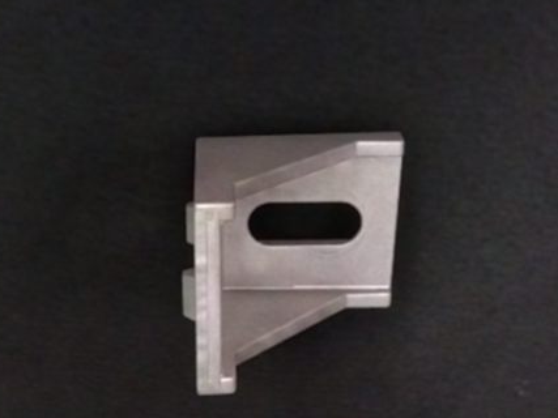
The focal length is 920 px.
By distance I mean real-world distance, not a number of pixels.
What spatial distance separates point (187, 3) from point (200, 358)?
6.4 centimetres

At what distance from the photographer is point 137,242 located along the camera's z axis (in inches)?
7.42

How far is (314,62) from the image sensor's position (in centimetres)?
17.6

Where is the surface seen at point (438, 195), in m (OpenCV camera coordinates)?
(0.032, -0.002, 0.189)

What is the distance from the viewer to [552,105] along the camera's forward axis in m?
0.183

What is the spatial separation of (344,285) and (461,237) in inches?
1.06

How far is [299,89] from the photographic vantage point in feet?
0.583

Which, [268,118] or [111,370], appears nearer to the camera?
[268,118]

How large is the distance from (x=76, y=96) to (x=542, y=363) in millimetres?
118

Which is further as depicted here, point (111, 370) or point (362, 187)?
point (111, 370)

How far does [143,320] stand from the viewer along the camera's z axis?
0.196 meters

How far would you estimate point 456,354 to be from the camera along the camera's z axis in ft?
0.676

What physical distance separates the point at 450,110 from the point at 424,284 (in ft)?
0.126

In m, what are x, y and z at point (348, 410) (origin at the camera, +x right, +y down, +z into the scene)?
(0.016, 0.047, 0.211)

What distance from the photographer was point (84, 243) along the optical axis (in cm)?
18.8

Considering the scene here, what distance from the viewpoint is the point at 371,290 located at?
0.187 metres
